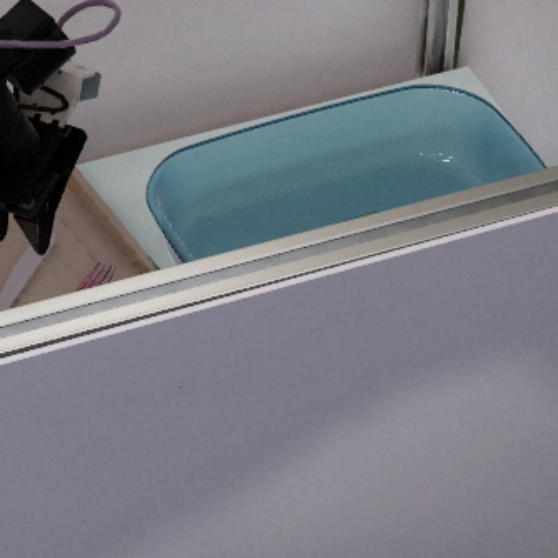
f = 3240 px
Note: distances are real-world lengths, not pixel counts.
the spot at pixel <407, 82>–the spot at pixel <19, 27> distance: 67 centimeters
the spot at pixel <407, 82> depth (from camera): 340 centimeters
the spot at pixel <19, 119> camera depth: 288 centimeters
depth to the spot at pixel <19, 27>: 284 centimeters
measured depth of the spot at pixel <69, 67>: 296 centimeters
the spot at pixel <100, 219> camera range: 320 centimeters
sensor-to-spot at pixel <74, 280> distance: 315 centimeters
